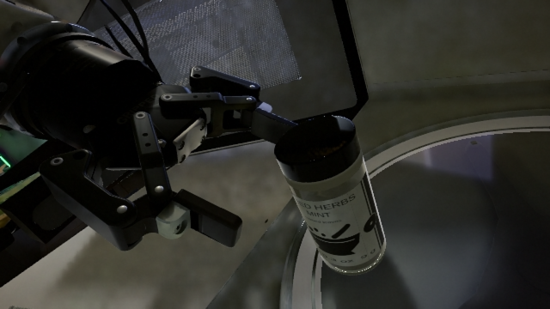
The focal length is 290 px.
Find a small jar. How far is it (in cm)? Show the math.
Position in the image: (362, 244)
Edges: (309, 229), (376, 206)
Size in the image = sqrt((376 - 309)**2 + (229 - 206)**2) = 71 px
Physical size ~ 4.1 cm
Distance = focal length * physical size / size in the image = 290 * 4.1 / 71 = 16.7 cm
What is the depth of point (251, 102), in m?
0.217
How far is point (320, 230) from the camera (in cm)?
16.1
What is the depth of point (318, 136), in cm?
15.0
